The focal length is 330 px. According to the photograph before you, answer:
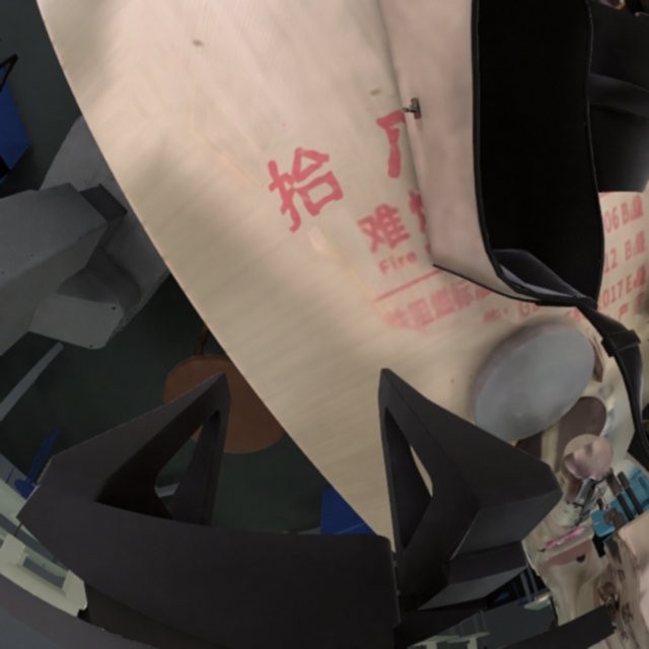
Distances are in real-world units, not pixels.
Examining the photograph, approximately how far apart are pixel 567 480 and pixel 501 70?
1.491 feet

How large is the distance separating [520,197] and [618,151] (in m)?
0.134

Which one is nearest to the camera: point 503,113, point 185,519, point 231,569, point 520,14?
point 231,569

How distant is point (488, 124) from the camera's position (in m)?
0.227

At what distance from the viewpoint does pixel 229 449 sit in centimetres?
84.7

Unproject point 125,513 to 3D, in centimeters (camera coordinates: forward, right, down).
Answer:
(4.2, -3.4, 3.2)

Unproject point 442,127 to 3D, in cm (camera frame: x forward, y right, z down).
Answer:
(16.6, 7.1, -11.9)

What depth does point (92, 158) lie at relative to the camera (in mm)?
645

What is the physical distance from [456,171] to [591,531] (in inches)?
24.54

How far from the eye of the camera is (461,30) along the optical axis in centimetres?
10.9

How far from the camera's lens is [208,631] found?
0.096 ft

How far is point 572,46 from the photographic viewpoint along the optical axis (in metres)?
0.106

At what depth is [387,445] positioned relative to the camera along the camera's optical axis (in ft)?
0.340

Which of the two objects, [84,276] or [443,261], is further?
[84,276]

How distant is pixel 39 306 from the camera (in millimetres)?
608

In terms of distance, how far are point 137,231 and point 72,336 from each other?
0.345 m

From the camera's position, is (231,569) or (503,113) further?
(503,113)

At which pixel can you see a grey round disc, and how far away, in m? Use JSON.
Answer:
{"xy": [512, 397], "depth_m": 0.356}
